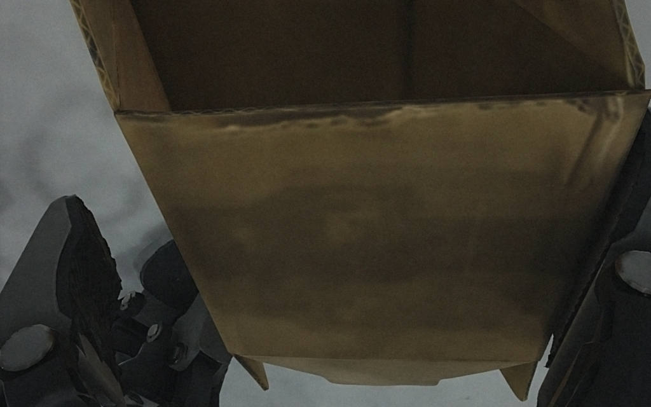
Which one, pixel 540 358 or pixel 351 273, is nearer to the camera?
pixel 351 273

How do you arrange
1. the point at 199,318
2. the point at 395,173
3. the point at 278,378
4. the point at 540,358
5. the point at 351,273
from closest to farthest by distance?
the point at 395,173, the point at 351,273, the point at 540,358, the point at 199,318, the point at 278,378

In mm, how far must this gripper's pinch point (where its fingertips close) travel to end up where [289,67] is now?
43

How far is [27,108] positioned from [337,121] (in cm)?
14.8

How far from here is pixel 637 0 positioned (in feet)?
0.453

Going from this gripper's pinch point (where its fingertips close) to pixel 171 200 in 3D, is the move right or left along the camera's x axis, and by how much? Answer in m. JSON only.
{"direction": "left", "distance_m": 0.028}

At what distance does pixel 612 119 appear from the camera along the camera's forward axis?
0.077 metres

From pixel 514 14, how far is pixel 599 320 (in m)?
0.058

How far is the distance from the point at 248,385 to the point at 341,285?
250 millimetres

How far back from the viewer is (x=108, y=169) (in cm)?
20.0

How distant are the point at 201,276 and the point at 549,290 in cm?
7.5

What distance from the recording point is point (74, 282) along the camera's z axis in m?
0.097

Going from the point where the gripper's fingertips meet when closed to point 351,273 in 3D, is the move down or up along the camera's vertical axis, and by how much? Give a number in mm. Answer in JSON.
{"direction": "down", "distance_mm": 25}

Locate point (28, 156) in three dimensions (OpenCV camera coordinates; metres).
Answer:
(-0.114, -0.018, 0.198)

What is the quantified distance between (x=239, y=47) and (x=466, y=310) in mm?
99

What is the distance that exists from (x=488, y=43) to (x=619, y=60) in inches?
1.53

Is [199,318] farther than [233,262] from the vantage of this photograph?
Yes

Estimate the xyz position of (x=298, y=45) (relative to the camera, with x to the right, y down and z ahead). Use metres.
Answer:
(-0.008, -0.047, 0.153)

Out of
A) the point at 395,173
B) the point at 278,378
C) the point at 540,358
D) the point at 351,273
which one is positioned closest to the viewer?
the point at 395,173

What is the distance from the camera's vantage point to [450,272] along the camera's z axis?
4.18 inches

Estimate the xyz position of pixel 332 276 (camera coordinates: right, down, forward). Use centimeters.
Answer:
(0.2, 1.6, 11.0)

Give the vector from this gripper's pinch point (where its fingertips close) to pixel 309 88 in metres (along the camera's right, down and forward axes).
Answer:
(-0.004, -0.026, 0.033)

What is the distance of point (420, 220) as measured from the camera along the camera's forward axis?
9.6cm

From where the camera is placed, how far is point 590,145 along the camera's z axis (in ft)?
0.264

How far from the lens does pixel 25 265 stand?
9.9 cm

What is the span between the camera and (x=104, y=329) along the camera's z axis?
0.108 meters

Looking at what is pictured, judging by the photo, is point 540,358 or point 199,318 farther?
point 199,318
